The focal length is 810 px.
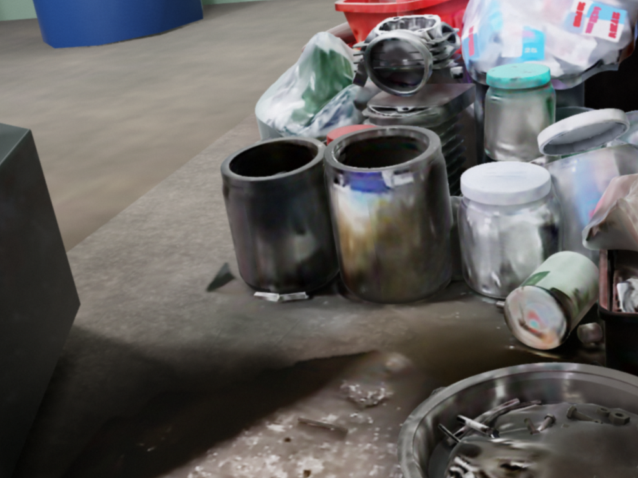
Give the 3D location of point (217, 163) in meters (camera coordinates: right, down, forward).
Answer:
(-0.178, -0.132, 1.411)

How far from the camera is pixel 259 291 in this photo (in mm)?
964

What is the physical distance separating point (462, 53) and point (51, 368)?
0.660 m

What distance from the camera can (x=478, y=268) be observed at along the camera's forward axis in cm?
87.7

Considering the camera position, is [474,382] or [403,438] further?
[474,382]

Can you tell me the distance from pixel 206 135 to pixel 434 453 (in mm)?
1078

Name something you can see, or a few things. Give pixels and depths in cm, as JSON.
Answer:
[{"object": "pale green can", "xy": [548, 302], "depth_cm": 76.5}]

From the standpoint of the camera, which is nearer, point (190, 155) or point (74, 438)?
point (74, 438)

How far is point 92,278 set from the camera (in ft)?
3.472

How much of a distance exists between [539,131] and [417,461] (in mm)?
474

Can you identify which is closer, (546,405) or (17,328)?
(546,405)

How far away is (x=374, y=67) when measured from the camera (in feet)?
3.334

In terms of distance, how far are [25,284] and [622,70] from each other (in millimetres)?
922

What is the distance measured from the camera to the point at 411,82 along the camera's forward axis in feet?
3.327

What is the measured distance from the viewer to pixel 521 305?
2.577ft

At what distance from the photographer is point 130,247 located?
1135mm

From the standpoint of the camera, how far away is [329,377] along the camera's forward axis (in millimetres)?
796

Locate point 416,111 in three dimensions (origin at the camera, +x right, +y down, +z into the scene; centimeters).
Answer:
(12.0, -15.8, 100.9)
